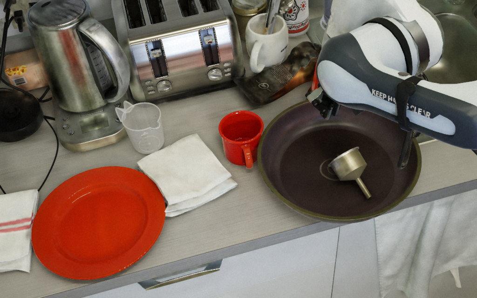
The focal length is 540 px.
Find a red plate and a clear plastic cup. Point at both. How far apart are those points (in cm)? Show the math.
Red plate: at (119, 214), depth ≈ 106.1 cm
Clear plastic cup: at (132, 116), depth ≈ 115.3 cm
Difference across the image ≈ 19.9 cm
Depth difference = 115.3 − 106.1 = 9.2 cm
Distance = √(difference across the image² + depth difference²) = √(19.9² + 9.2²) = 21.9 cm
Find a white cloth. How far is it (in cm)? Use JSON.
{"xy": [186, 176], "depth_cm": 108.7}
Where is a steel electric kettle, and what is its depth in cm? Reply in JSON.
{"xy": [94, 68], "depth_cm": 115.7}
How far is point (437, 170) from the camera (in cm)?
107.6
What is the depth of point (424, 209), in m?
1.14
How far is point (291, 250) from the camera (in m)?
1.13
